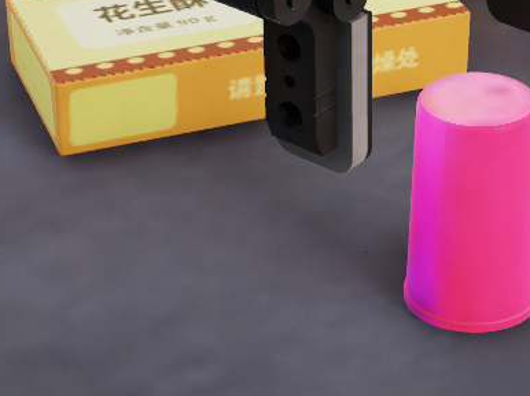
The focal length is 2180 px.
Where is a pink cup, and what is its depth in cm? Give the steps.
Position in the image: (494, 228)
Edge pixels: (472, 72), (472, 332)
Size in pixels = 332 − 72 = 260 px
Actual size ≈ 6.1 cm
Distance = focal length × actual size ÷ size in pixels = 2180 × 6.1 ÷ 260 = 51.1 cm
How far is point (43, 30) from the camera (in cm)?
60.1
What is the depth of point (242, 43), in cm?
59.5
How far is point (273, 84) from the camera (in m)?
0.457
